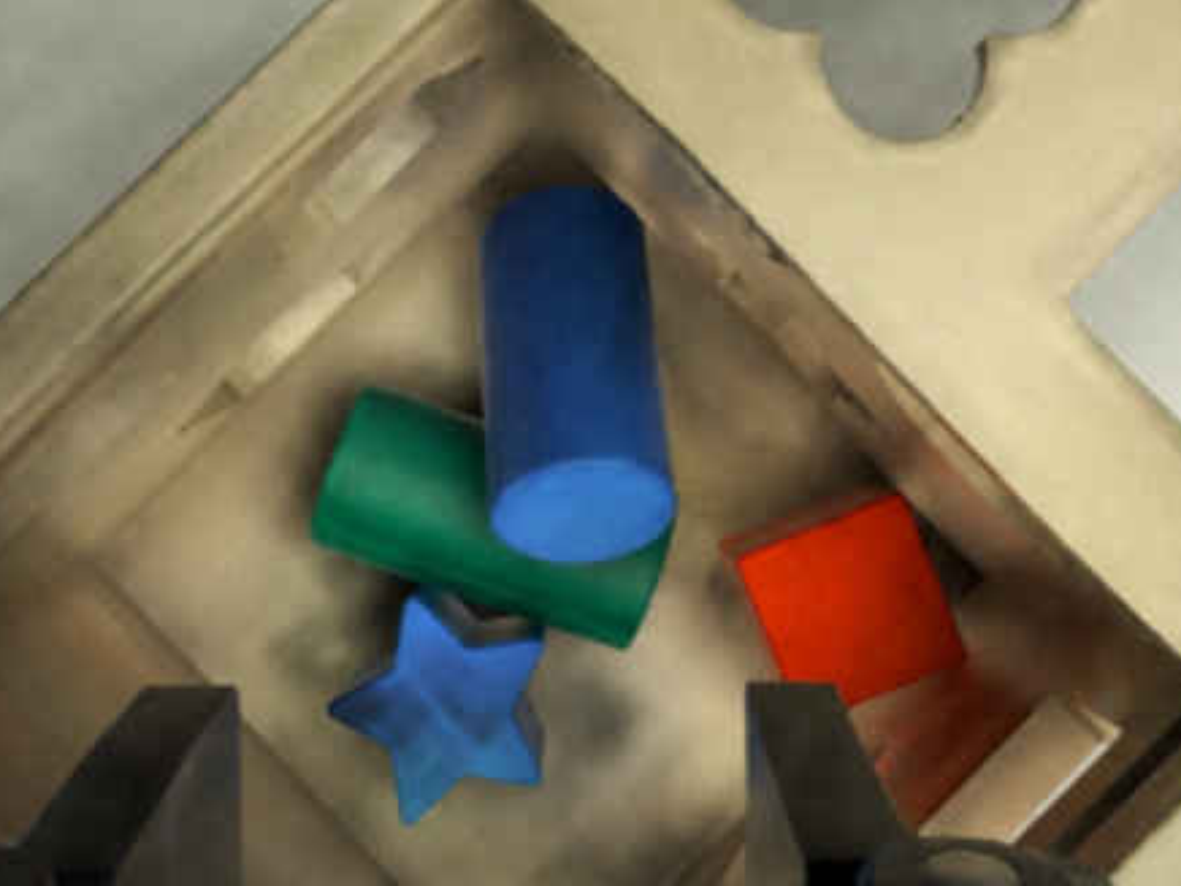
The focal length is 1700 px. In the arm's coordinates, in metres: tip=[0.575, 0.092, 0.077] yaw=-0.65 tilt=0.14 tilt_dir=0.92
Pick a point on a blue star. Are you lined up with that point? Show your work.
Blue star: pixel (434, 692)
Spot straight below the gripper: (536, 600)
Gap right in the image ≈ -0.017 m
Gap up in the image ≈ -0.014 m
Image right, in the arm's axes = (cos(yaw), sin(yaw)) = (cos(-0.65), sin(-0.65)) = (0.796, -0.605)
Image up, in the arm's axes = (-sin(yaw), cos(yaw)) = (0.605, 0.796)
Move = gap right * image right + gap up * image up = -0.017 * (0.796, -0.605) + (-0.014) * (0.605, 0.796) = (-0.022, -0.001) m
Target = tip + move = (0.575, 0.092) + (-0.022, -0.001) = (0.553, 0.091) m
Distance to move = sqrt((-0.022)^2 + (-0.001)^2) = 0.022 m
Lined up (within 0.02 m)? 0.022 >= 0.02, so no
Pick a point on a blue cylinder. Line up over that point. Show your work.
Blue cylinder: pixel (575, 413)
Spot straight below the gripper: (536, 600)
Gap right in the image ≈ 0.007 m
Gap up in the image ≈ 0.033 m
Image right, in the arm's axes = (cos(yaw), sin(yaw)) = (cos(-0.65), sin(-0.65)) = (0.796, -0.605)
Image up, in the arm's axes = (-sin(yaw), cos(yaw)) = (0.605, 0.796)
Move = gap right * image right + gap up * image up = 0.007 * (0.796, -0.605) + 0.033 * (0.605, 0.796) = (0.026, 0.022) m
Target = tip + move = (0.575, 0.092) + (0.026, 0.022) = (0.601, 0.114) m
Distance to move = sqrt(0.026^2 + 0.022^2) = 0.034 m
Lined up already (within 0.02 m)? 0.034 >= 0.02, so no
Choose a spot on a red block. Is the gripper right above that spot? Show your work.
Red block: pixel (803, 592)
Spot straight below the gripper: (536, 600)
Gap right in the image ≈ 0.044 m
Gap up in the image ≈ 0.003 m
Image right, in the arm's axes = (cos(yaw), sin(yaw)) = (cos(-0.65), sin(-0.65)) = (0.796, -0.605)
Image up, in the arm's axes = (-sin(yaw), cos(yaw)) = (0.605, 0.796)
Move = gap right * image right + gap up * image up = 0.044 * (0.796, -0.605) + 0.003 * (0.605, 0.796) = (0.037, -0.024) m
Target = tip + move = (0.575, 0.092) + (0.037, -0.024) = (0.612, 0.068) m
Distance to move = sqrt(0.037^2 + (-0.024)^2) = 0.044 m
Lined up (within 0.02 m)? 0.044 >= 0.02, so no
